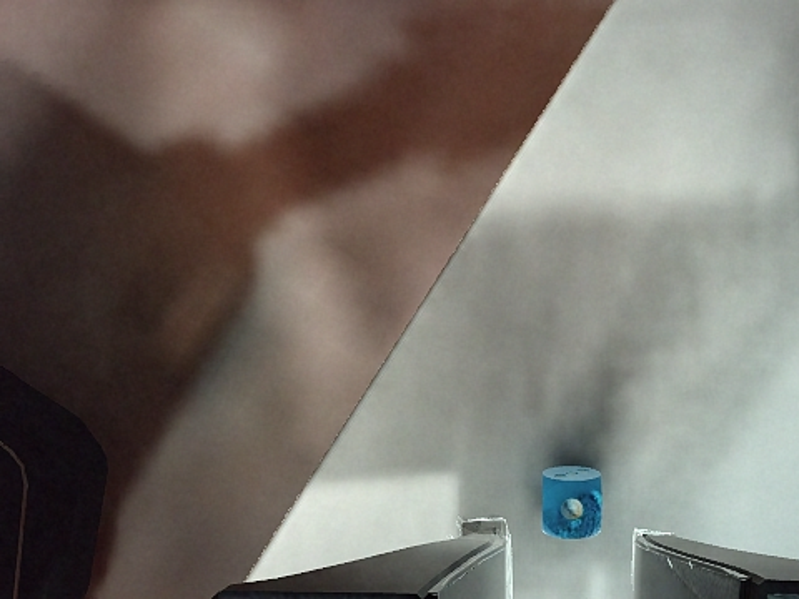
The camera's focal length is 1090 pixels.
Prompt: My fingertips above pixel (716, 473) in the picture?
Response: No.

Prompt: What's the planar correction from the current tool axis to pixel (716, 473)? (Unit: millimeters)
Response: Move 33 millimeters right and 6 millimeters up to align with pixel (716, 473).

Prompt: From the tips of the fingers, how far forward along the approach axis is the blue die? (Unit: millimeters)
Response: 17 millimeters in the pointing direction.

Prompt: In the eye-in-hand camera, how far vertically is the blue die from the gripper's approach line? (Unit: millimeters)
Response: Nudge it 6 millimeters up.

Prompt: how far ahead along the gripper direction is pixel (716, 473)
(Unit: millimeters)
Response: I'd say 29 millimeters.

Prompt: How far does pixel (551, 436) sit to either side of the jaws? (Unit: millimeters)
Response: 3 millimeters left, roughly.

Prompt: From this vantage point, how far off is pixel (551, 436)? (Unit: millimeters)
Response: Looks like 239 millimeters.

